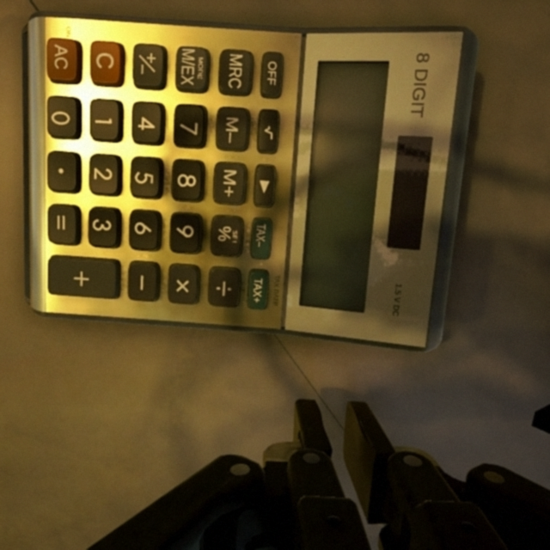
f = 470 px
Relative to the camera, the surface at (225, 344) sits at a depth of 0.18 m.
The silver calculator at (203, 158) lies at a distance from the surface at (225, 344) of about 0.07 m.
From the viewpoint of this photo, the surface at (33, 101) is 0.16 m away.
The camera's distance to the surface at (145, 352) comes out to 0.18 m.
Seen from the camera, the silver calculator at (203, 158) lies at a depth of 0.16 m.
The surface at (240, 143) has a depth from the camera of 0.15 m.
